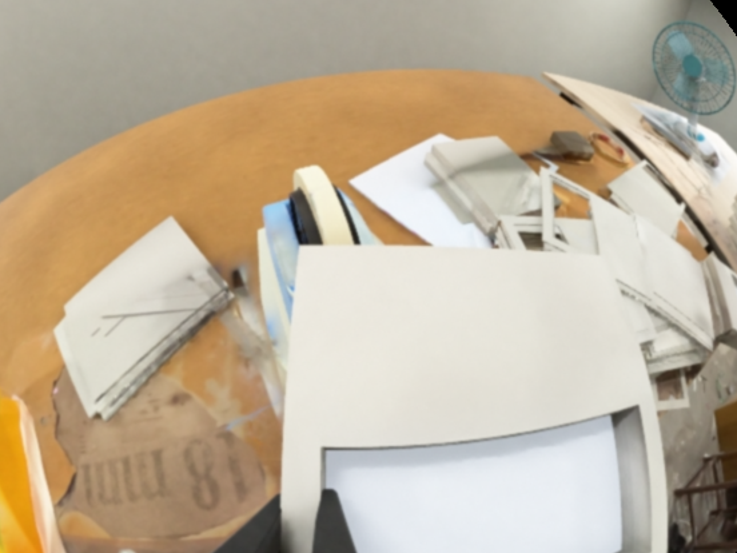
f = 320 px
the yellow tape dispenser at x=14, y=417 forward distance from tips along the tool axis: 75 millimetres
forward gripper travel left to the grey card sheet at x=180, y=286: 177 millimetres
the yellow tape dispenser at x=14, y=417 L/R of the gripper: left
